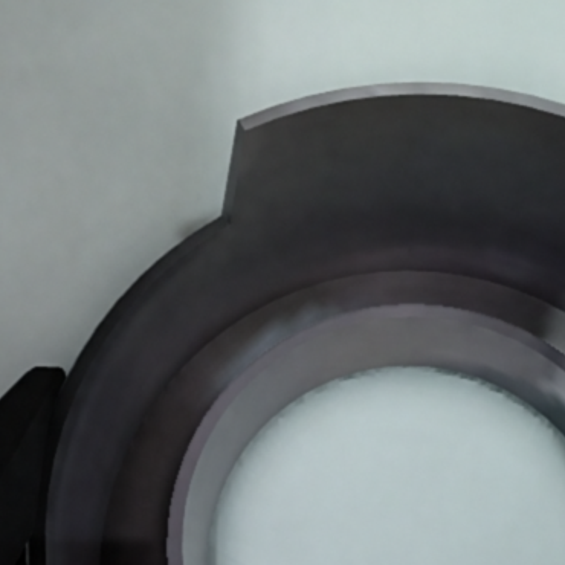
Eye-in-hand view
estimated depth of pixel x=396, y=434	123 millimeters
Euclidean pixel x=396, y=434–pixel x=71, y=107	63 millimeters
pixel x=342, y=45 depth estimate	150 millimeters
